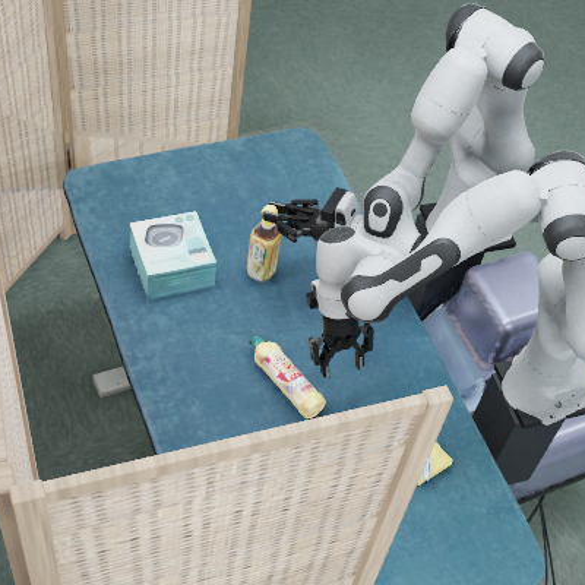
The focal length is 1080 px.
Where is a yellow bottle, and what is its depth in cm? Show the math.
Position in the image: (268, 360)
Edge pixels: (257, 345), (318, 412)
Size in the image = sqrt((318 - 257)**2 + (412 - 345)**2) = 91 px
Real size ~ 20.2 cm
Distance from the camera = focal length * real size / size in the image = 1080 * 20.2 / 91 = 239.7 cm
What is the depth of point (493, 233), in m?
1.945
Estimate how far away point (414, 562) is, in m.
2.188
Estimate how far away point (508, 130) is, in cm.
239.6
